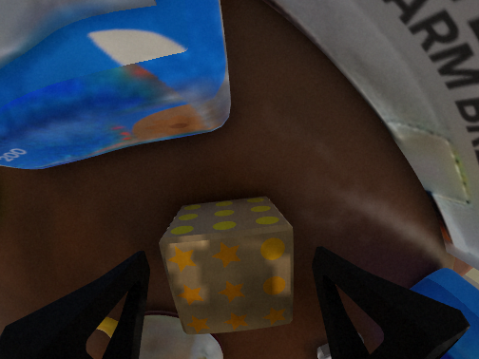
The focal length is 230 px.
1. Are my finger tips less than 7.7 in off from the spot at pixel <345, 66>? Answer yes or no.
yes
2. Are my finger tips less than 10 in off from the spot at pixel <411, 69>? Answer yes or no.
yes
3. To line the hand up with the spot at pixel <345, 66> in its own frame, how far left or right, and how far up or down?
right: 2.9 in, then up: 3.7 in
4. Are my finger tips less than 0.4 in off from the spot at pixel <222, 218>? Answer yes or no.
no
